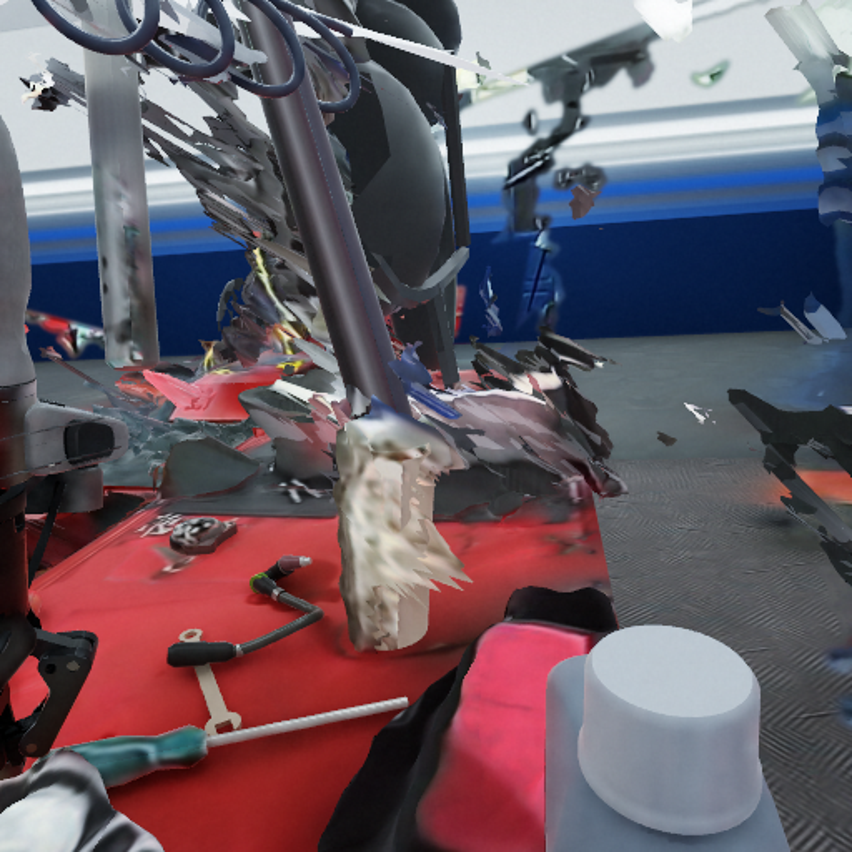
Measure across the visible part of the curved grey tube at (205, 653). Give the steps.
Physical size ~ 4.7 cm
Edges: (168, 653), (232, 653)
Size in the image = 232 - 168 = 64 px
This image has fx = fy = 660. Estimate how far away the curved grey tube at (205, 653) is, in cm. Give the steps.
Depth = focal length * physical size / size in the image = 660 * 4.7 / 64 = 48.5 cm
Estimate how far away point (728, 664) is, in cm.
13.6
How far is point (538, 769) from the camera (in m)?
0.352
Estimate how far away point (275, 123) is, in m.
0.488
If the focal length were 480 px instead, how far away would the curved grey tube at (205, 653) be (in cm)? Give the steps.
Depth = focal length * physical size / size in the image = 480 * 4.7 / 64 = 35.2 cm
